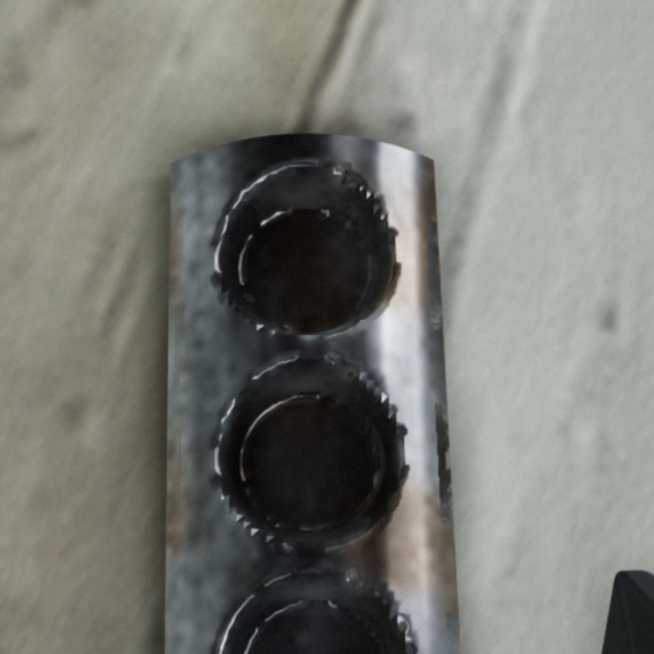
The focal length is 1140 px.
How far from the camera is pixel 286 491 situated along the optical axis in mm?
127

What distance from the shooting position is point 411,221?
134 mm

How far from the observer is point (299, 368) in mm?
126

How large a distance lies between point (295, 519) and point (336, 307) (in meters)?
0.025

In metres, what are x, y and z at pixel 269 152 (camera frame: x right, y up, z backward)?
(-0.007, 0.020, -0.131)

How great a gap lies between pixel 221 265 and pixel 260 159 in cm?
1.3

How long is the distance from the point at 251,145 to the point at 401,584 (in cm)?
5.2

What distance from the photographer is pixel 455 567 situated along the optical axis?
126mm

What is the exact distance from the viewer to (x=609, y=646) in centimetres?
10.8

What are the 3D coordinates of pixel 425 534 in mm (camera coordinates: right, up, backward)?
(11, -22, -123)

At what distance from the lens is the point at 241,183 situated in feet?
0.431

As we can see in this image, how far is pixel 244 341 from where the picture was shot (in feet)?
0.413

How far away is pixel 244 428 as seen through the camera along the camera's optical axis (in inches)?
5.05

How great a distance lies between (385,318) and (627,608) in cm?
4.2
